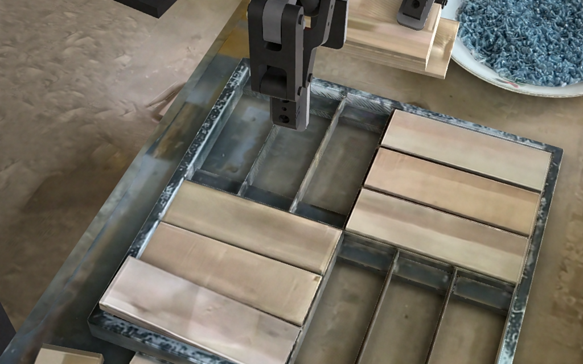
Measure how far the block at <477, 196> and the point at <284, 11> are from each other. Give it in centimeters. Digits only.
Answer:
37.4
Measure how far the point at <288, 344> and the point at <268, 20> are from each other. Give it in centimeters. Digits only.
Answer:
30.5
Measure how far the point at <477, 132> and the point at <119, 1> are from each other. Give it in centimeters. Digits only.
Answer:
40.6
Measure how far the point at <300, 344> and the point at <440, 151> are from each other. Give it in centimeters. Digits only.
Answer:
22.4
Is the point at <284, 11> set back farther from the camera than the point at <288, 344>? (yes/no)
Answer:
No
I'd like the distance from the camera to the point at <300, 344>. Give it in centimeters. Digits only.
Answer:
63.8
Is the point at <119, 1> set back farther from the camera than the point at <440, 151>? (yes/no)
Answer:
Yes
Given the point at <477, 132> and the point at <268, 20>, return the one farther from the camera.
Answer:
point at <477, 132>
